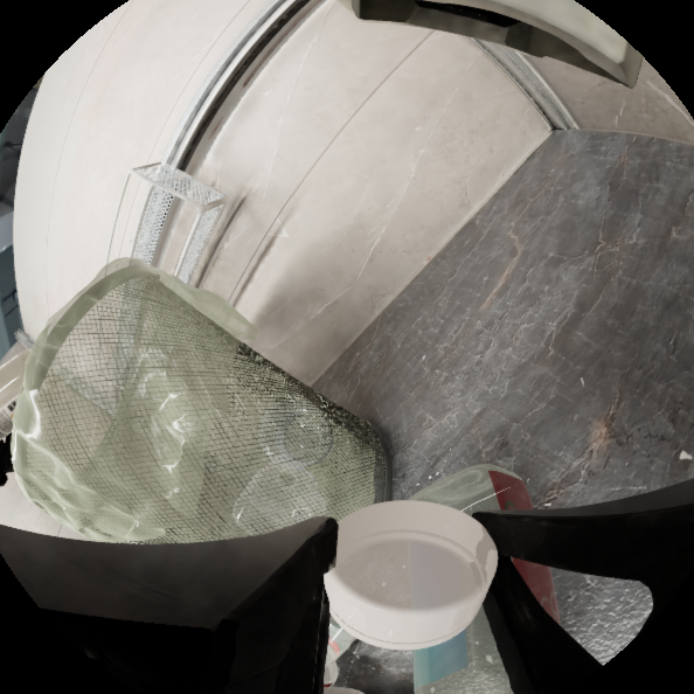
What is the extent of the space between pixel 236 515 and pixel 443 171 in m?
0.47

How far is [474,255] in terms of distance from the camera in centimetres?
30.5

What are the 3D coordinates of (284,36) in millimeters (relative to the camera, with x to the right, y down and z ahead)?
(-91, -435, 214)

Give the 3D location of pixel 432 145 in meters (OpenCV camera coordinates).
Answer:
(0.123, -0.292, 0.322)

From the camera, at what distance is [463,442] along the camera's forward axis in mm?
199

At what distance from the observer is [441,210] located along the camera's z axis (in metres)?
0.38

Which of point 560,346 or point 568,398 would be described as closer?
point 568,398

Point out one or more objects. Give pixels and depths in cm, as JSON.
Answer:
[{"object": "mesh bin", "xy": [356, 425], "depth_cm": 26.7}, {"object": "hanging wire basket", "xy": [165, 180], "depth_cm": 26.1}]

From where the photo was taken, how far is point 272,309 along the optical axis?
49.4cm

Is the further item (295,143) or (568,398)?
(295,143)

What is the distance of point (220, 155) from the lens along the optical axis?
32.9 cm

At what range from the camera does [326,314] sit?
1.624ft

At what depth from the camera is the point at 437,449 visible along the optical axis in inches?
8.54

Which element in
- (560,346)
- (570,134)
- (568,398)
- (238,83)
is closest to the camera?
(568,398)

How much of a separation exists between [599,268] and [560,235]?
6.5 cm

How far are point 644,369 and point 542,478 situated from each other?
0.09m

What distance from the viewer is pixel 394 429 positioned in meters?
0.28

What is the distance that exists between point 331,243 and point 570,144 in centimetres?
38.9
